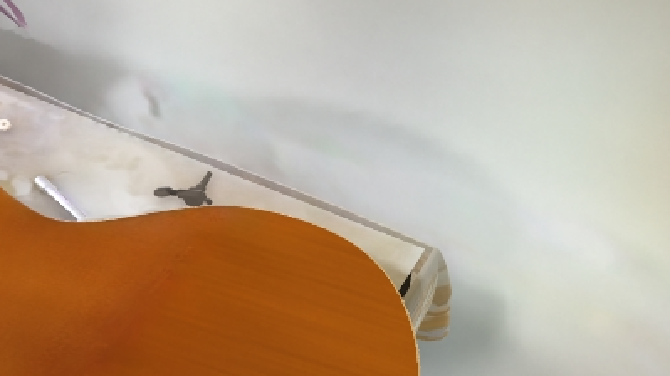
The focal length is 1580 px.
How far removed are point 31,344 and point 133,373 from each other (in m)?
0.078

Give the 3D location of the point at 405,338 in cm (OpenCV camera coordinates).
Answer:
(5.1, 10.9, 114.4)

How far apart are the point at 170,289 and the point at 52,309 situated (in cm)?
8.6

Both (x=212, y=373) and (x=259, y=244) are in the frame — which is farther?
(x=259, y=244)

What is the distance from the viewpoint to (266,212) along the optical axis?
4.032 ft

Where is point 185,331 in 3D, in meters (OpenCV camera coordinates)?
(-0.107, 0.103, 1.139)

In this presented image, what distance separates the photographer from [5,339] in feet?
3.698

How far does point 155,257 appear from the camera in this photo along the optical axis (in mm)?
1191

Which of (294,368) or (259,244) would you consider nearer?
(294,368)

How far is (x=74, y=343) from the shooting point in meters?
1.127

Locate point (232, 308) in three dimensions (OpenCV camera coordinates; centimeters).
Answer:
(-7.5, 8.8, 115.7)

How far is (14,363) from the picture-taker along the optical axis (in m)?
1.111

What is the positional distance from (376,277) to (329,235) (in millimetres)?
55

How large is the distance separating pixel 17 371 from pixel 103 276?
106 millimetres

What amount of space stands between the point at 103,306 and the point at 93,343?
36 millimetres

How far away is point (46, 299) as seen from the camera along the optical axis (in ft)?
3.795

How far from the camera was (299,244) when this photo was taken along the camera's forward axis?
1.206 m

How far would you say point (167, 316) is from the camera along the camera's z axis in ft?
3.770

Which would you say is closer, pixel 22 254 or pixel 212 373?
pixel 212 373

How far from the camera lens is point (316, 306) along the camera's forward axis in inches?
45.74

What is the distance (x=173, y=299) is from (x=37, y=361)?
11.0 cm
